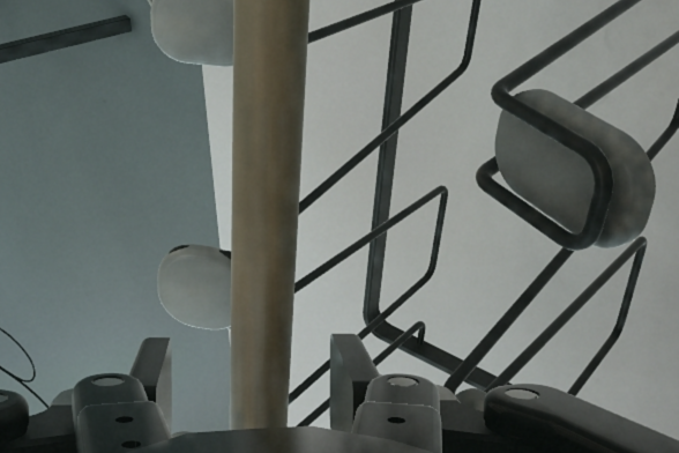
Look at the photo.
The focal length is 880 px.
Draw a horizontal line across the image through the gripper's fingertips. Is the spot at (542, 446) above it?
Nope.

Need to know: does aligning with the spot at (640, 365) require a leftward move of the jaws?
Nope.

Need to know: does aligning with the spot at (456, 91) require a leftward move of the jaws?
Nope.

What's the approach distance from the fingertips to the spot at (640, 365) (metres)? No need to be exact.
0.33 m.

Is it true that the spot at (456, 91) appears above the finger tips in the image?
Yep.

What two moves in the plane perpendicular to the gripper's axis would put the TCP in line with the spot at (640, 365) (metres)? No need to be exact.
Right by 0.24 m, then down by 0.10 m.

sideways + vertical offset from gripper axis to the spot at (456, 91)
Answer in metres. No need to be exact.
Right by 0.13 m, then up by 0.07 m.

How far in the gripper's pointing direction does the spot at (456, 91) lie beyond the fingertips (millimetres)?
348 mm.

